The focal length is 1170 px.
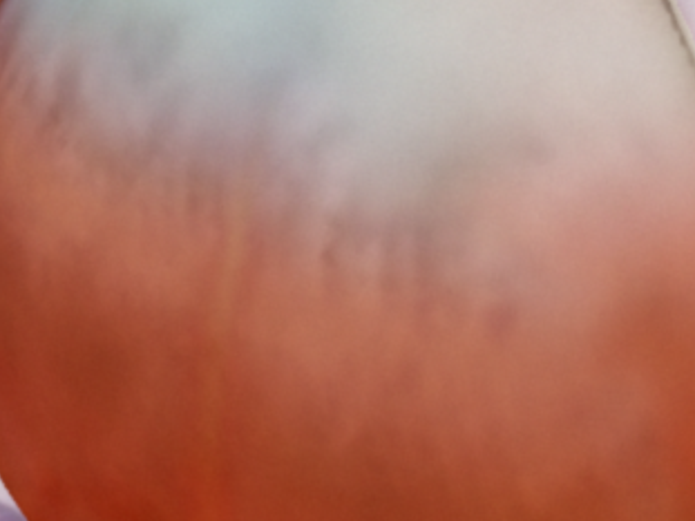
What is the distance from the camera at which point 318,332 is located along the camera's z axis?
0.191ft

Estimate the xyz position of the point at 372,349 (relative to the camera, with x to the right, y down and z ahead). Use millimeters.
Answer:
(1, 4, 57)

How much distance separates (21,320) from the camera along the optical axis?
71mm

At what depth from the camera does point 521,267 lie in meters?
0.054

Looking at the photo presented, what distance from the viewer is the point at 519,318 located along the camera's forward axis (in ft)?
0.179

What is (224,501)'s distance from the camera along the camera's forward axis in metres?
0.065

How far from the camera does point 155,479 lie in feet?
0.221

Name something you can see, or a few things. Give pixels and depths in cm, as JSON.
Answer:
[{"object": "round red vegetable", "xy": [394, 77], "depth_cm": 5.6}]

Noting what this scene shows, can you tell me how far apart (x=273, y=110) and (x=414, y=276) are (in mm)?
11

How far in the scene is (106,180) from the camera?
0.064 m

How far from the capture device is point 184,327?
2.47 inches

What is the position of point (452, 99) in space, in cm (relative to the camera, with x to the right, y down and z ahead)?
(0.5, -0.7, 5.5)
